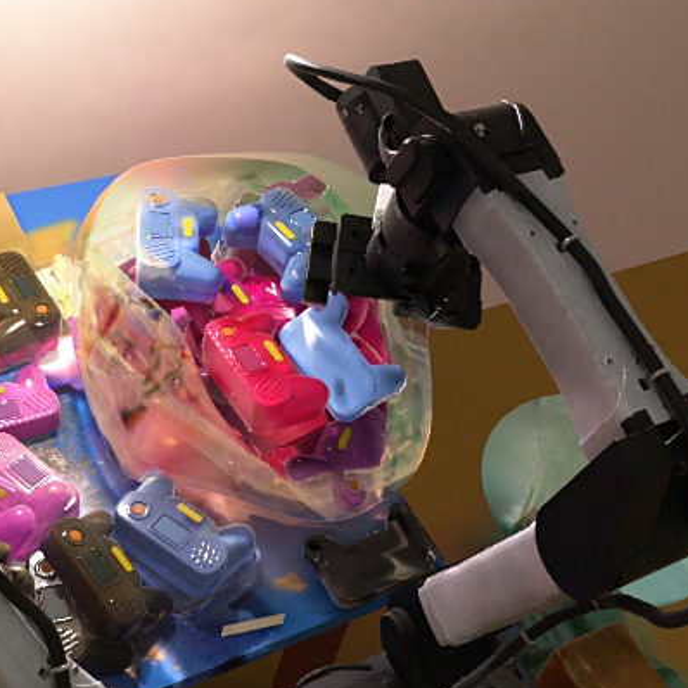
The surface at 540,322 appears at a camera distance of 74.1 cm.
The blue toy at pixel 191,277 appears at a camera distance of 111.8 cm.
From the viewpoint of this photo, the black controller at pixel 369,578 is 113.5 cm away.
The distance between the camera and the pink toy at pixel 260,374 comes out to 107.6 cm.
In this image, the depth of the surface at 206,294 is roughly 113.2 cm.
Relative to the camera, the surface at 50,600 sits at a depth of 102.9 cm.
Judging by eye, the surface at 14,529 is 102.3 cm from the camera.
